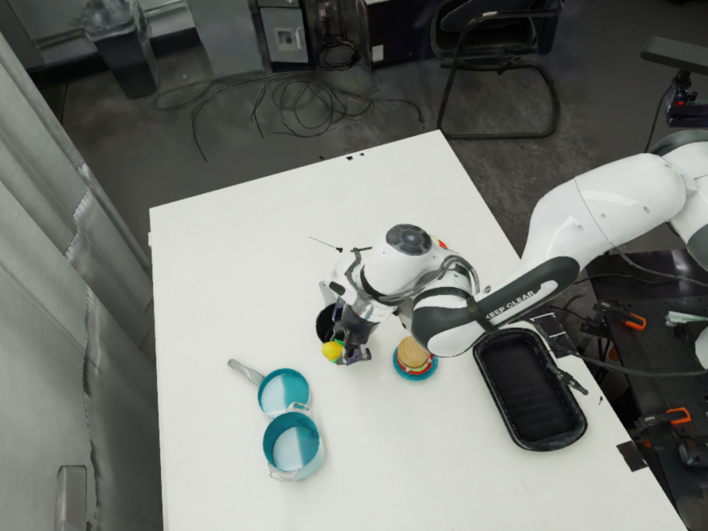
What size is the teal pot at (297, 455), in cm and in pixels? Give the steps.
Physical span ~ 12.3 cm
Edge pixels: (263, 450), (319, 434)
Apparent span = sqrt((319 - 263)**2 + (450 - 434)**2) = 58 px
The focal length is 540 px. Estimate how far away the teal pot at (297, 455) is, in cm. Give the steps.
Distance = focal length * physical span / apparent span = 540 * 12.3 / 58 = 114.5 cm
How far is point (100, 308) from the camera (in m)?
1.631
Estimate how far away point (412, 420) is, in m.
1.135
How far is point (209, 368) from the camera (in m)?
1.273
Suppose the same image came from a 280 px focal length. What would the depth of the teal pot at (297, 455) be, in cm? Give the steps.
Distance = focal length * physical span / apparent span = 280 * 12.3 / 58 = 59.4 cm
